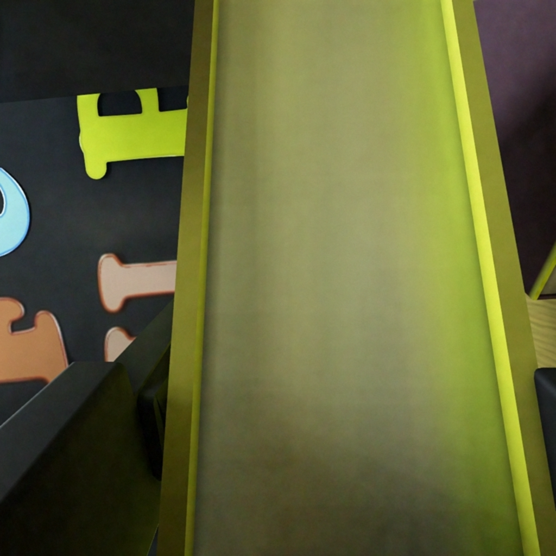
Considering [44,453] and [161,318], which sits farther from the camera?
[161,318]

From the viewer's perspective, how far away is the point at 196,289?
0.03m

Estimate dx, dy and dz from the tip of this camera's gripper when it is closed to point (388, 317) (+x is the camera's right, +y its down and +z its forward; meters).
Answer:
(0.006, -0.001, -0.036)

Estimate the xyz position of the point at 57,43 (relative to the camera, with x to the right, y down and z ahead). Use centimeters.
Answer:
(-26.4, -28.1, 36.9)

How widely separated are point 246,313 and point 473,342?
2.5 cm

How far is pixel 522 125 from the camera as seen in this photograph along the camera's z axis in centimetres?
19.7

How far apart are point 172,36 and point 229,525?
1.565 feet

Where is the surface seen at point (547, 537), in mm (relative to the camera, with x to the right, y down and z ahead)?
(23, 23, 27)

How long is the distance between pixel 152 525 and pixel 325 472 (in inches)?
0.97

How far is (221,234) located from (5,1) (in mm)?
474

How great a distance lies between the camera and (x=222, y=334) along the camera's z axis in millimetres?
35

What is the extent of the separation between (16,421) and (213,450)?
0.057 ft

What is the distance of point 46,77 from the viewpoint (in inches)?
16.82

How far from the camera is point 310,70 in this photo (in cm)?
4.2

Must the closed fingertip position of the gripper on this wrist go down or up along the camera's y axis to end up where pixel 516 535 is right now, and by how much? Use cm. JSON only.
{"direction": "down", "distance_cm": 1.9}

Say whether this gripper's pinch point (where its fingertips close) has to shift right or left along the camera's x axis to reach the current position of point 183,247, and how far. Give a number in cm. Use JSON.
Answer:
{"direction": "left", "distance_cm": 1.7}

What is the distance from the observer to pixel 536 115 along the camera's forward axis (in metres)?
0.19

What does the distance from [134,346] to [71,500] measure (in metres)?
0.02

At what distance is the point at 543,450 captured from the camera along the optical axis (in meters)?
0.03

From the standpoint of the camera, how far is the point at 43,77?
0.43 metres

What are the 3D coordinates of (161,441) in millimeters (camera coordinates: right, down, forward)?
(-14, 19, 37)

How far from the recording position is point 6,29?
1.135 feet

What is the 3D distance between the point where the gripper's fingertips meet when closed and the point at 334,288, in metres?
0.04
